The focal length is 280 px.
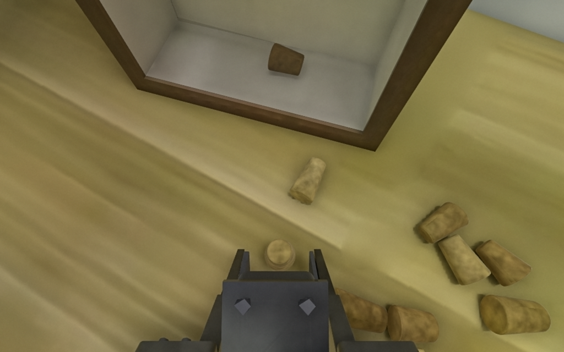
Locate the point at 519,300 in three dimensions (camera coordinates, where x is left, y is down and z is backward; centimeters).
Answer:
(-15.5, 8.2, -18.2)

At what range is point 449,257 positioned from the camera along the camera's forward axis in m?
0.195

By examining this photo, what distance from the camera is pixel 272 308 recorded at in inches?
2.77

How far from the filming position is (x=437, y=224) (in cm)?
19.7

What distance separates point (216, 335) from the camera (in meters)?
0.105

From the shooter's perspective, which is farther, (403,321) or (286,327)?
(403,321)

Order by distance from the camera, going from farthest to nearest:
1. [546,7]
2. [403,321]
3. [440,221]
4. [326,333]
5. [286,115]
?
1. [546,7]
2. [286,115]
3. [440,221]
4. [403,321]
5. [326,333]

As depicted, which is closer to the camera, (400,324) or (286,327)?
(286,327)

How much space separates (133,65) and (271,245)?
0.184 m

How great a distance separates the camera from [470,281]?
184 mm

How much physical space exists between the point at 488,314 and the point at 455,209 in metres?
0.071

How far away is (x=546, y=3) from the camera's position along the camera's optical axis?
0.257 meters

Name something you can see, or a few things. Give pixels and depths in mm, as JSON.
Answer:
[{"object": "light tan cork", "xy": [281, 249], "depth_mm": 172}, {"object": "pale cork", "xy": [462, 267], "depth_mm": 188}]

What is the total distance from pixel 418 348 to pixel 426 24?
0.187m

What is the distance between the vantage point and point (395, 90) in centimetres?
17.0

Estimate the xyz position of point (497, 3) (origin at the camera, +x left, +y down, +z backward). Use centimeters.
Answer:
(-21.2, -17.1, -27.4)

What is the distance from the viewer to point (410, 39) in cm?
13.8

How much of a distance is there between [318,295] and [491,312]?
0.181 meters
